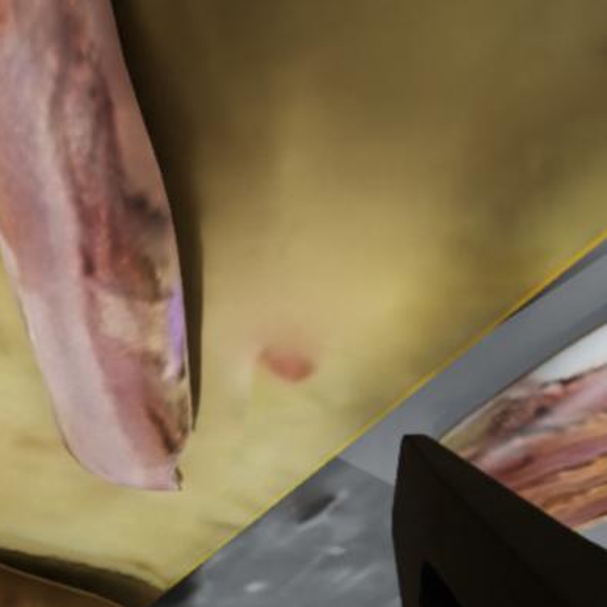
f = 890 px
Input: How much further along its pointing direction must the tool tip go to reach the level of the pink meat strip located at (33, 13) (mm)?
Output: 51 millimeters ahead.
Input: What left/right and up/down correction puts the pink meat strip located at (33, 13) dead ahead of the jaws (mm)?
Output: Jog 22 millimeters to the left and 45 millimeters up.
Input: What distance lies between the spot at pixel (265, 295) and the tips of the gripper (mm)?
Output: That's about 83 millimeters.
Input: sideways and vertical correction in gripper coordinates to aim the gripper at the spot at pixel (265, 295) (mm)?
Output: The in-plane displacement from the gripper axis to the spot at pixel (265, 295) amounts to 15 millimeters to the right and 16 millimeters down.
